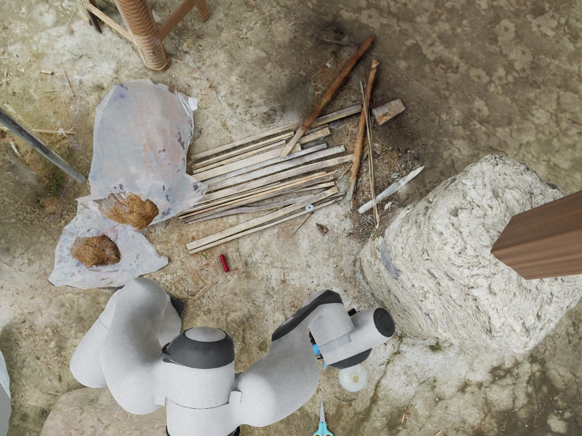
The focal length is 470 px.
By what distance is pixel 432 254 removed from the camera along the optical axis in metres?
0.842

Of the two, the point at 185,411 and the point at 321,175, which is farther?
the point at 321,175

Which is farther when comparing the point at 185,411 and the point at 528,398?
the point at 528,398

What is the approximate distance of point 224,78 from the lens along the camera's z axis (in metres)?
1.518

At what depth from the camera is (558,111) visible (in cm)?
154.7

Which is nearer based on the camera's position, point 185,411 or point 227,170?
point 185,411

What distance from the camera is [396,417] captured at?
1.347 metres

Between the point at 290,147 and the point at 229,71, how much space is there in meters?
0.332

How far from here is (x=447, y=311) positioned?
3.129 feet

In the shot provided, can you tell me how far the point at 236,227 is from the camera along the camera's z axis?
4.659 feet

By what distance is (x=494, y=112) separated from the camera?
1537 mm

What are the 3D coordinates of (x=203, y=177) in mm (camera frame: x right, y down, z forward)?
(-267, -124, 1435)

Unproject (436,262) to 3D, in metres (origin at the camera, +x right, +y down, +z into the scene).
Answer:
(0.263, 0.081, 0.854)

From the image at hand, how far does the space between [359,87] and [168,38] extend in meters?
0.641

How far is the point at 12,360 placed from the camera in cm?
130.8

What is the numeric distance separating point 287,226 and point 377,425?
629 millimetres

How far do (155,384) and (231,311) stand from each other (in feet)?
2.015
